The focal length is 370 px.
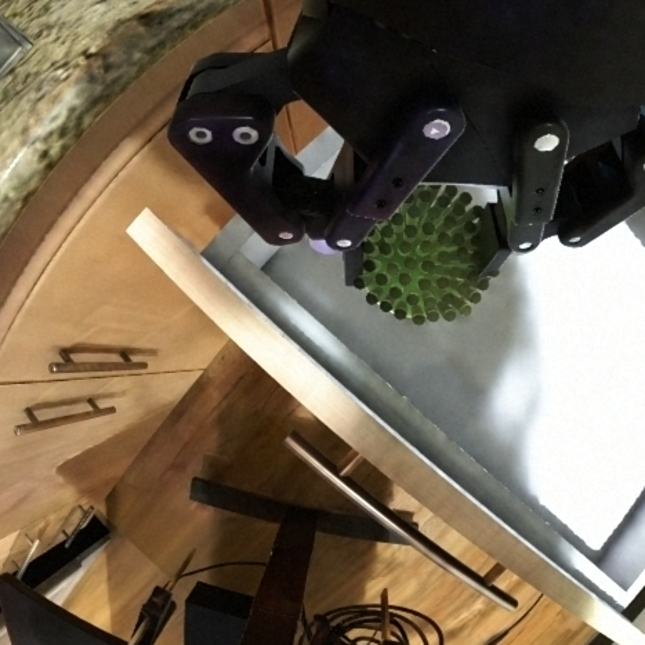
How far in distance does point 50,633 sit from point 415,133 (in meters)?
0.506

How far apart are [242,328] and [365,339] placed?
0.104m

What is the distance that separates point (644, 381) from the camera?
0.232 m

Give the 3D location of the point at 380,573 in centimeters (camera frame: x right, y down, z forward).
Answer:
(15.9, 72.6, 90.4)

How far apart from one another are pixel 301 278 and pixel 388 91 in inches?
7.54

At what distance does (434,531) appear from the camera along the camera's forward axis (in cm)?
90.9

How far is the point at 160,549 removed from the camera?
937mm

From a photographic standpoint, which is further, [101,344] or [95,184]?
[101,344]

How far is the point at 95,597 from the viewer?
36.44 inches

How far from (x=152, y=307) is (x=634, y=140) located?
0.497 metres

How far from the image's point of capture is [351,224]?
107mm

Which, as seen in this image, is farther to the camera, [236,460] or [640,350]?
[236,460]

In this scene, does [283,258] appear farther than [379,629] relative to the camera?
No

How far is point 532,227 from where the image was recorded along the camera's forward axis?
0.334 ft

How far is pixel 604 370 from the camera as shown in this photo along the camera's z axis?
235 millimetres

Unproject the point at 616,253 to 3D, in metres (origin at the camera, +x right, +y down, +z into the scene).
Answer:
(0.246, -0.061, 0.243)

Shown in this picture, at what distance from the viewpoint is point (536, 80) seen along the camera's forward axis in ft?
0.110

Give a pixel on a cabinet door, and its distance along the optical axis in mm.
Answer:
[39, 452], 407 mm
